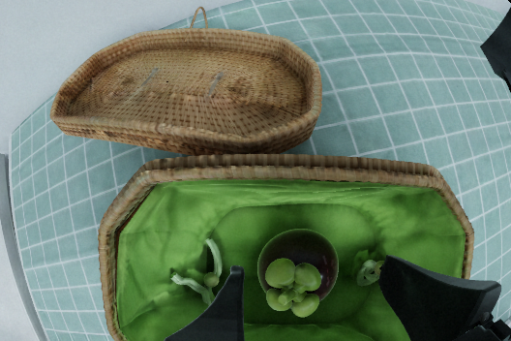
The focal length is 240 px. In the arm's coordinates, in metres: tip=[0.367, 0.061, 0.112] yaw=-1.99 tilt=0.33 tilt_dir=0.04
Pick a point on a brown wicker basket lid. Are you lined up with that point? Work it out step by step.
Brown wicker basket lid: at (135, 90)
Where the gripper would land: (310, 262)
Error right in the image ~ -0.156 m
Error up in the image ~ 0.157 m
Image right, in the arm's axes = (cos(yaw), sin(yaw)) = (cos(-1.99), sin(-1.99)) = (-0.407, -0.913)
Image up, in the arm's axes = (-sin(yaw), cos(yaw)) = (0.913, -0.407)
Move = error right * image right + error up * image up = -0.156 * (-0.407, -0.913) + 0.157 * (0.913, -0.407) = (0.207, 0.079) m
Goal = tip + move = (0.367, 0.061) + (0.207, 0.079) = (0.574, 0.140) m
Distance to move = sqrt(0.207**2 + 0.079**2) = 0.222 m
Lined up (within 0.02 m)? 0.222 >= 0.02, so no
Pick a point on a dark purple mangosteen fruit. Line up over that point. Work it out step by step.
Dark purple mangosteen fruit: at (289, 267)
Where the gripper would land: (310, 262)
Error right in the image ~ -0.014 m
Error up in the image ~ -0.002 m
Image right, in the arm's axes = (cos(yaw), sin(yaw)) = (cos(-1.99), sin(-1.99)) = (-0.407, -0.913)
Image up, in the arm's axes = (-sin(yaw), cos(yaw)) = (0.913, -0.407)
Move = error right * image right + error up * image up = -0.014 * (-0.407, -0.913) + (-0.002) * (0.913, -0.407) = (0.004, 0.014) m
Goal = tip + move = (0.367, 0.061) + (0.004, 0.014) = (0.371, 0.075) m
Distance to move = sqrt(0.004**2 + 0.014**2) = 0.015 m
Lined up before the move (within 0.02 m)? 0.015 < 0.02, so yes
